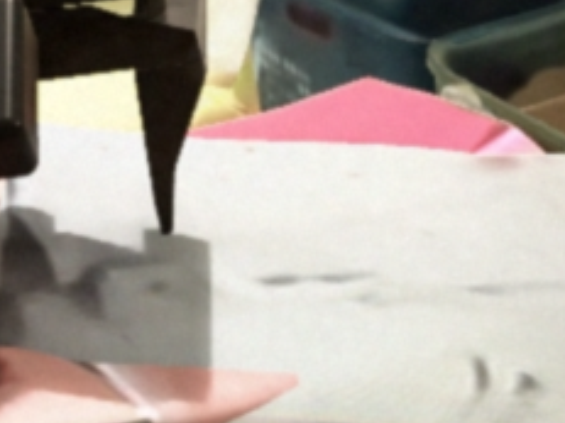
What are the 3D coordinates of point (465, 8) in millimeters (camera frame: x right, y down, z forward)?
(246, -276, 2074)

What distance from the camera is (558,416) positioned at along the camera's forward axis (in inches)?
18.06

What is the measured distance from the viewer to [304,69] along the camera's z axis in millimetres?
2145

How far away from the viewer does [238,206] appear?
1.669ft

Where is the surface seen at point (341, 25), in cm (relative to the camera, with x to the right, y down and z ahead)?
(7.8, -24.9, 202.8)

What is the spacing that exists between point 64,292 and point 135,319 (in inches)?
0.92

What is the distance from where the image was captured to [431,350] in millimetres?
471

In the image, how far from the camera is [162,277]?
0.471 meters

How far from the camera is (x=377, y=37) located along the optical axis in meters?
1.968

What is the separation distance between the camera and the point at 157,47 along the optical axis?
41.3 centimetres

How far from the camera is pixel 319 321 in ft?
1.545

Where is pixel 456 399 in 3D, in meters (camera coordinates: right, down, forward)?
(0.051, 0.056, 0.458)

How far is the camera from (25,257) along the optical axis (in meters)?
0.463
